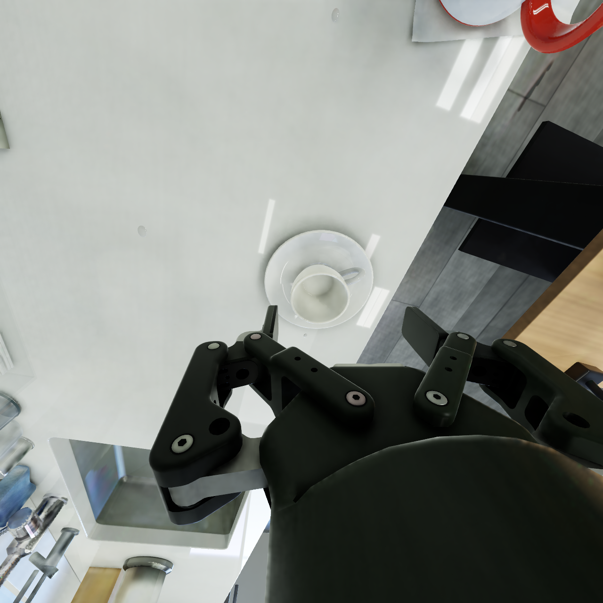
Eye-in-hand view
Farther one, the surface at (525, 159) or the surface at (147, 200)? The surface at (525, 159).
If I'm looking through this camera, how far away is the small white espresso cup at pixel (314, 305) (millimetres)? 288mm.
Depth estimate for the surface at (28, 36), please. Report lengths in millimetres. 190mm.
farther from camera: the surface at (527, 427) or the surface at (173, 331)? The surface at (173, 331).
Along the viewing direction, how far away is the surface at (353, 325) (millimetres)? 338mm.
